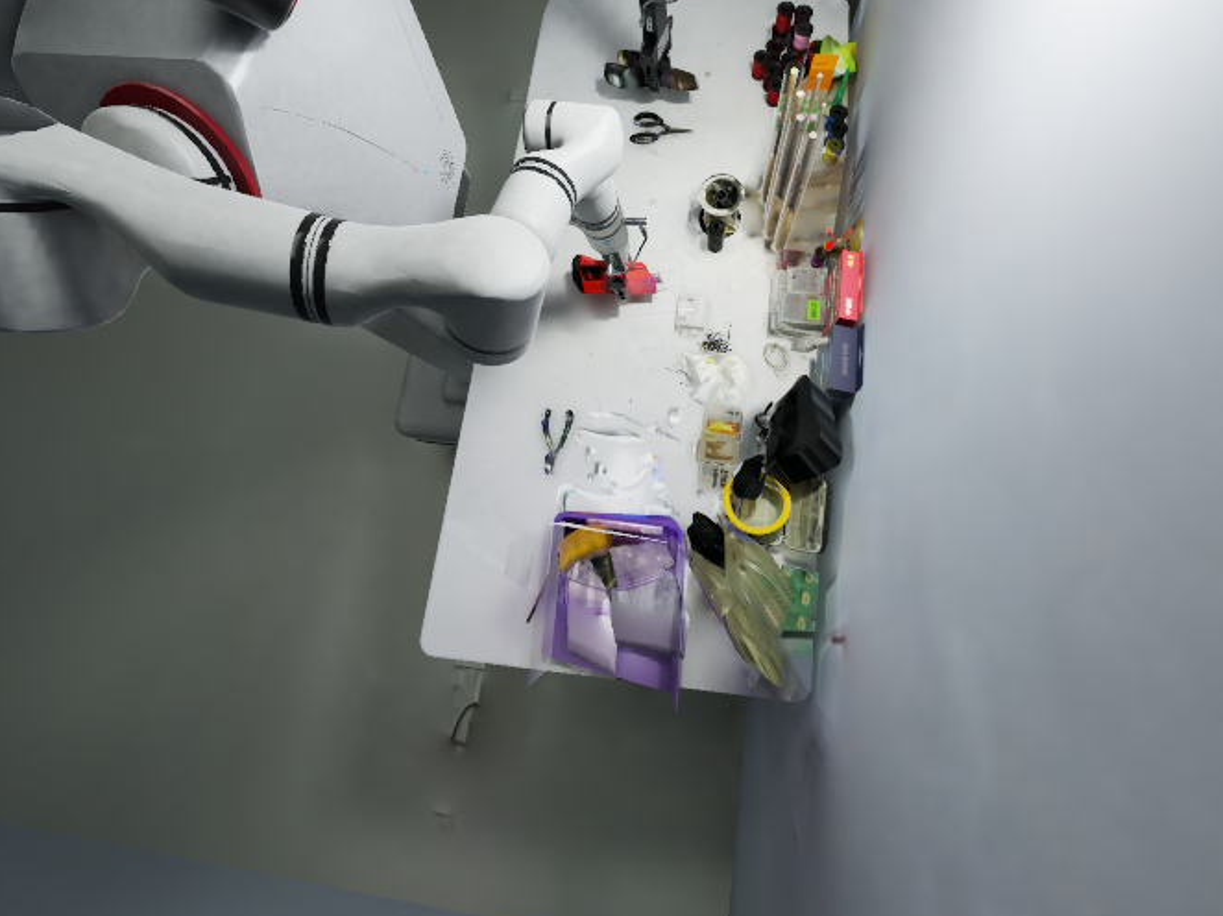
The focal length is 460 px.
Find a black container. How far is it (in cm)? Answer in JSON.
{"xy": [795, 440], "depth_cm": 63.5}
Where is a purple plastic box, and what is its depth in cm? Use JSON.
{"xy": [555, 643], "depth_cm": 69.7}
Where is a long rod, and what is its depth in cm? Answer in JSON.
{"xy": [802, 178], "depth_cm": 61.6}
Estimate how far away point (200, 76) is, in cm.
30.5
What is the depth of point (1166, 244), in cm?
21.8
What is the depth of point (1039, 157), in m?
0.32
